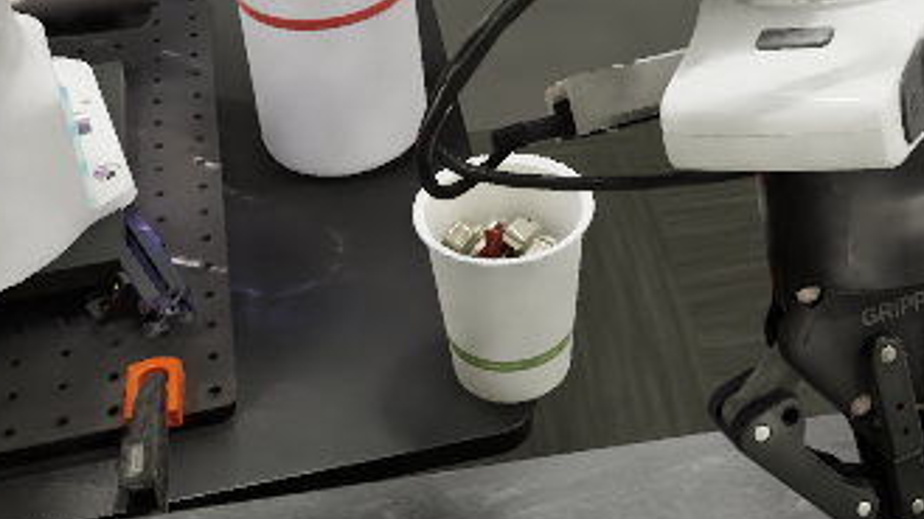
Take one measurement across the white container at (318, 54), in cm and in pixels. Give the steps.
Actual span ≈ 10.5 cm
Opposite edges: (244, 31), (415, 2)
Span in the image = √((415 − 244)² + (31 − 2)²) = 173 px
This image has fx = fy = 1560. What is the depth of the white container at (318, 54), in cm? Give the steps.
Distance = focal length × actual span / span in the image = 1560 × 10.5 / 173 = 94.7 cm
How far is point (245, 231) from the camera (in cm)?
94.6
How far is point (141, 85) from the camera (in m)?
1.051
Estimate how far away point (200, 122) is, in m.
1.016
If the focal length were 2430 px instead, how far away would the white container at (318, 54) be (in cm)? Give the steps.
Distance = focal length × actual span / span in the image = 2430 × 10.5 / 173 = 147.5 cm
